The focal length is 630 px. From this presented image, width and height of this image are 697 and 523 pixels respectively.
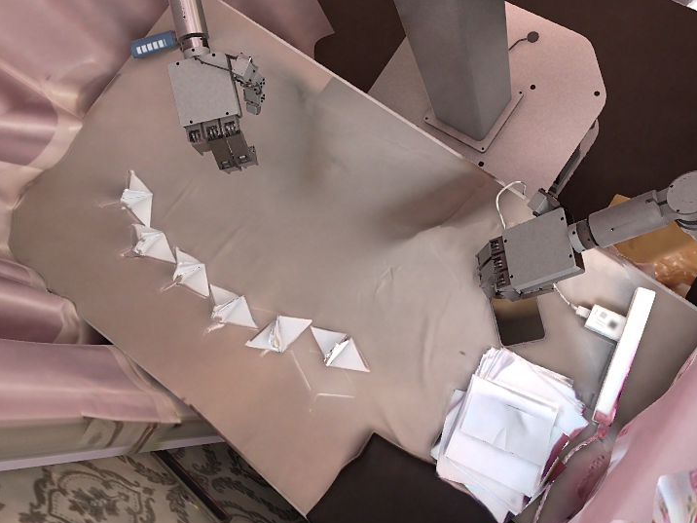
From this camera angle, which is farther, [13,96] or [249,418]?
[13,96]

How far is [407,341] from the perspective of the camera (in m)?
1.12

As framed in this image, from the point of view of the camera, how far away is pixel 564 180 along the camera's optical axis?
62.18 inches

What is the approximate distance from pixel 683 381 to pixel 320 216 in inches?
26.93

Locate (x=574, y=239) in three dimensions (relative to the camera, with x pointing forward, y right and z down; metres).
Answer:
(0.874, 0.316, -0.031)

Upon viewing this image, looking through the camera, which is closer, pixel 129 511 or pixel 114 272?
pixel 129 511

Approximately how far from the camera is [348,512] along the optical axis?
3.514 feet

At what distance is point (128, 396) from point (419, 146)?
0.70m

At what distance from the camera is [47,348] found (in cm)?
107.5

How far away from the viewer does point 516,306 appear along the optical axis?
107.5 centimetres

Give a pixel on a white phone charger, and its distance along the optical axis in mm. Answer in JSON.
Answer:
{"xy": [599, 316], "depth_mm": 1023}

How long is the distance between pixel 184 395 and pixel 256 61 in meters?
0.71

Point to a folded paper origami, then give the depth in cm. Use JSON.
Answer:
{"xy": [285, 334], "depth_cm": 119.0}

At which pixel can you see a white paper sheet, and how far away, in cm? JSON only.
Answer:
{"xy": [495, 416], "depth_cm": 102.7}

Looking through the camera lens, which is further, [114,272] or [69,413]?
[114,272]

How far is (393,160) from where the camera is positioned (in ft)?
3.96

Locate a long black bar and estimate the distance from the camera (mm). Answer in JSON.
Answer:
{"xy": [195, 492], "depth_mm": 1236}

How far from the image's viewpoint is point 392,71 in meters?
1.59

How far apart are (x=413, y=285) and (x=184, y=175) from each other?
549mm

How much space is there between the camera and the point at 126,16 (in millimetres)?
1467

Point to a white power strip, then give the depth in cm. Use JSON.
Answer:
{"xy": [631, 345], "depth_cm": 98.4}

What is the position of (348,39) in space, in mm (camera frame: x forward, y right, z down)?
(2124, 2, -748)
